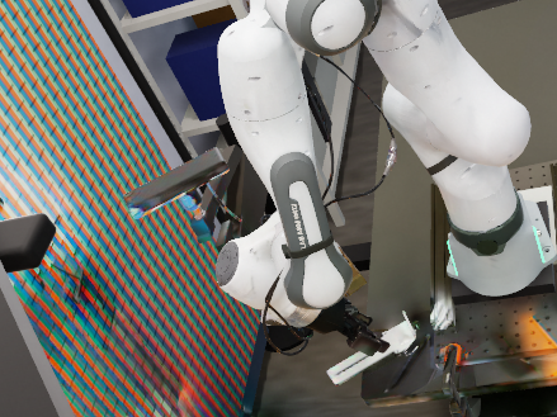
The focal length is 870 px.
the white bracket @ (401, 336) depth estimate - 1.53 m
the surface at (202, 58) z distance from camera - 2.76 m
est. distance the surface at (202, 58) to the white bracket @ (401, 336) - 1.49 m
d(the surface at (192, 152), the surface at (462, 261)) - 1.66 m
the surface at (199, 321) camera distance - 2.32 m
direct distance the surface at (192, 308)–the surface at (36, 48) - 0.80 m
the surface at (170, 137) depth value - 2.34 m
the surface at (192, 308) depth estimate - 2.29 m
